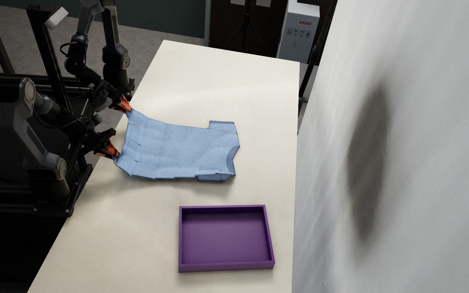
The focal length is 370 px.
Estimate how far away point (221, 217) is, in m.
1.191
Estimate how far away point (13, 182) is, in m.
1.226
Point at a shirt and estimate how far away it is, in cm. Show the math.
Location: (171, 150)
Edge pixels: (124, 140), (234, 156)
Size in the image = √((234 - 124)² + (156 - 140)²) = 111 px
Actual size ≈ 40.2 cm
Depth = focal length × actual size / size in the image = 370 × 40.2 / 111 = 134.0 cm
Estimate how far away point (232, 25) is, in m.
2.850
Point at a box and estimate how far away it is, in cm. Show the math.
Location: (240, 244)
Edge pixels: (178, 239), (270, 236)
Size in the image = √((270 - 178)² + (239 - 236)²) = 92 px
Actual size ≈ 27.9 cm
Depth = focal length × actual size / size in the image = 370 × 27.9 / 92 = 112.2 cm
